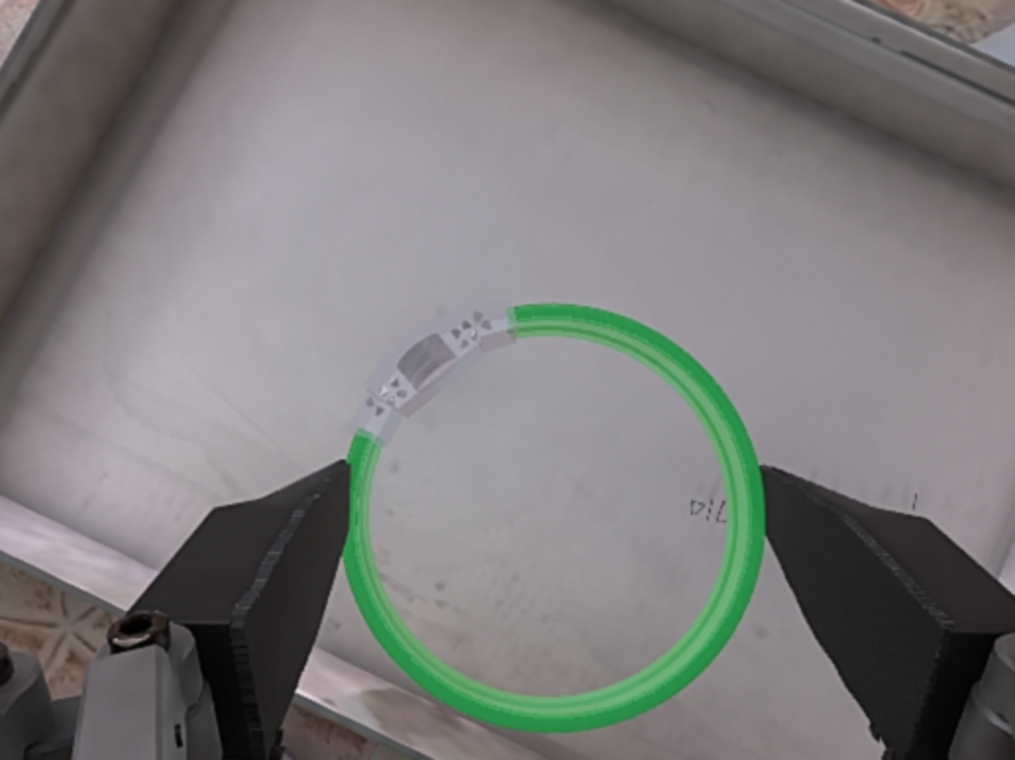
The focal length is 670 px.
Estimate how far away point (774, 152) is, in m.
0.204
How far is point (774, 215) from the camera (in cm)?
20.2
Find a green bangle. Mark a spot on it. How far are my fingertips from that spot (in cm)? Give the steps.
Where the fingertips would meet: pixel (551, 465), depth ≈ 13.6 cm
Green bangle: pixel (397, 395), depth ≈ 12.4 cm
Ahead = object depth − fingertip depth = 12.4 − 13.6 = -1.2 cm
Right of the fingertips ≈ -2.9 cm
Down from the fingertips ≈ -1.3 cm
Straight-line distance = √(ahead² + right² + down²) = √((-1.2)² + (-2.9)² + (-1.3)²) = 3.4 cm
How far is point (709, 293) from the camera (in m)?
0.200
